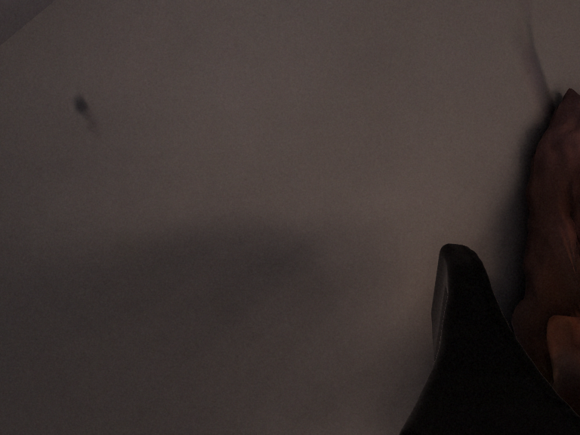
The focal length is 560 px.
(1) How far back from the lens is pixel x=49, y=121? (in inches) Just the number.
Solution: 6.9
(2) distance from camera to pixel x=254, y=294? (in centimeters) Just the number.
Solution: 17.5
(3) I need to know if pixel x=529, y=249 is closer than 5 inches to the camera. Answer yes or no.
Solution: no
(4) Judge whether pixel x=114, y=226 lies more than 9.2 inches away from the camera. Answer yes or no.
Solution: no
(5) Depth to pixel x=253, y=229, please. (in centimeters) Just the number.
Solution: 17.6
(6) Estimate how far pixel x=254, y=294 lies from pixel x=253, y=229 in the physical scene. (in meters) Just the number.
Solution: 0.020
